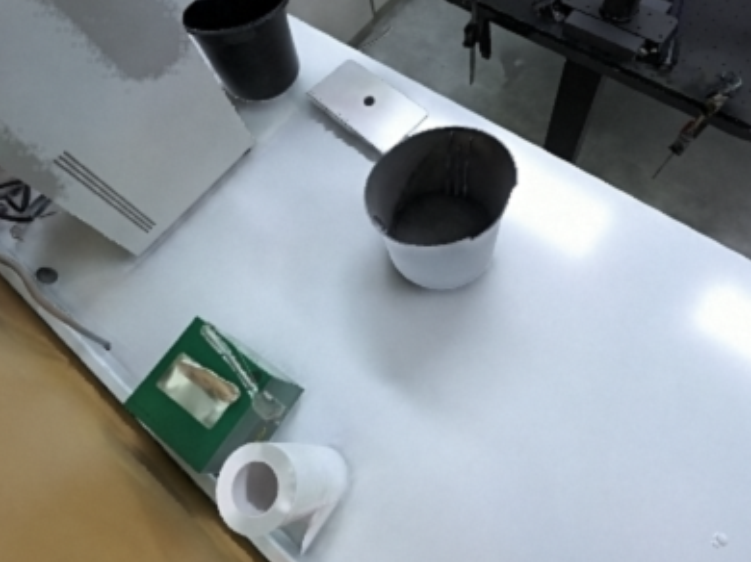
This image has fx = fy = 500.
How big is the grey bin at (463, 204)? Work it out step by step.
Actual span ≈ 20.0 cm
Edge pixels: (408, 278), (461, 125)
Span in pixels = sqrt((461 - 408)^2 + (278 - 125)^2) = 162 px
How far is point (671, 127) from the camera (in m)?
1.718
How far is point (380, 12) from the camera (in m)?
2.037
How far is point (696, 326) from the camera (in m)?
0.600
